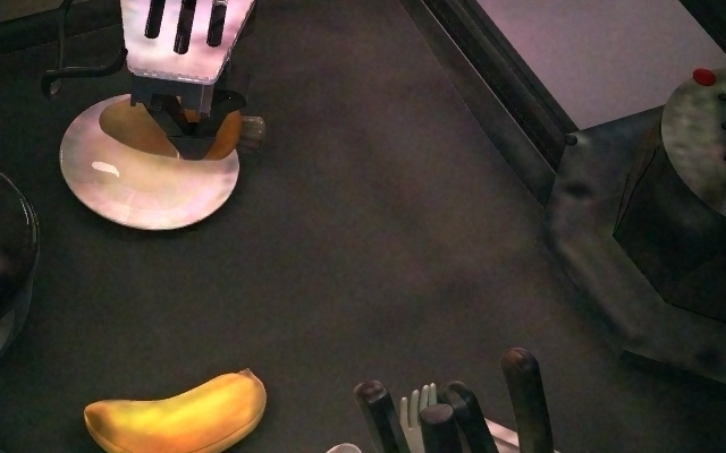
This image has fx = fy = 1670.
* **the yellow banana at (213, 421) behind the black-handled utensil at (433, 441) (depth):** 14.3 centimeters
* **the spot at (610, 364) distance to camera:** 91.5 centimeters
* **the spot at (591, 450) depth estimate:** 87.7 centimeters
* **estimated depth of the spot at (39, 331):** 86.5 centimeters
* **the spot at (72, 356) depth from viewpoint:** 85.9 centimeters
